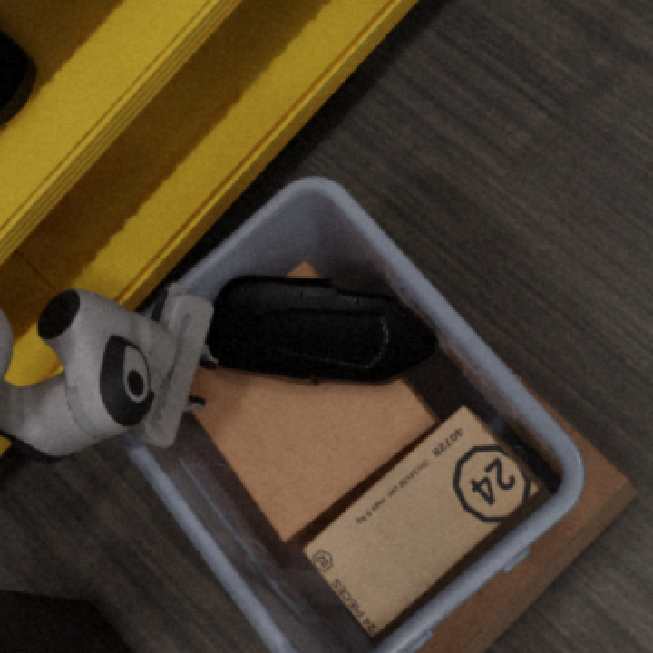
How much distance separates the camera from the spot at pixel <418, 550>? 196 cm.
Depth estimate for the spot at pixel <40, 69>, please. 211 cm.
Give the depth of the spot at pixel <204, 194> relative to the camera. 245 cm.
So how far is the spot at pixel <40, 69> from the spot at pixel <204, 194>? 43 cm.
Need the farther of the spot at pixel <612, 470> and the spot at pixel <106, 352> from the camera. The spot at pixel <612, 470>.
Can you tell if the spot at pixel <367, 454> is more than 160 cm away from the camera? Yes.
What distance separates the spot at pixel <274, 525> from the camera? 206 cm.
